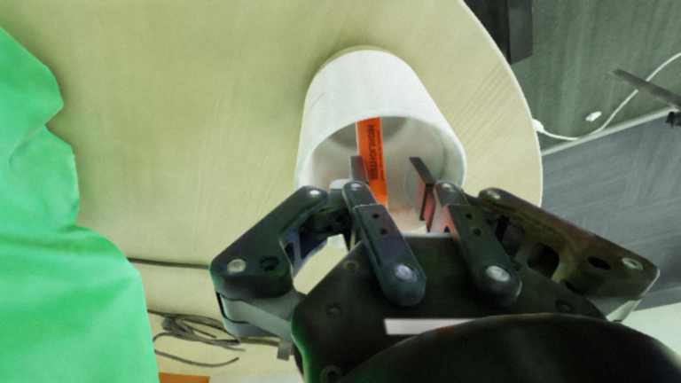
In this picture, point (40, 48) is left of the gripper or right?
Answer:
left
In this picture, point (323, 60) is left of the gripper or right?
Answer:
left
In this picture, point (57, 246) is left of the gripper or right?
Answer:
left
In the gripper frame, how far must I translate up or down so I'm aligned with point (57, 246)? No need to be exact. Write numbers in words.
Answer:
down by six centimetres
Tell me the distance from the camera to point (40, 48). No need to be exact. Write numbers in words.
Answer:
twenty centimetres
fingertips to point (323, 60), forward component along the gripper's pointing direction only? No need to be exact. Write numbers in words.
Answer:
eight centimetres
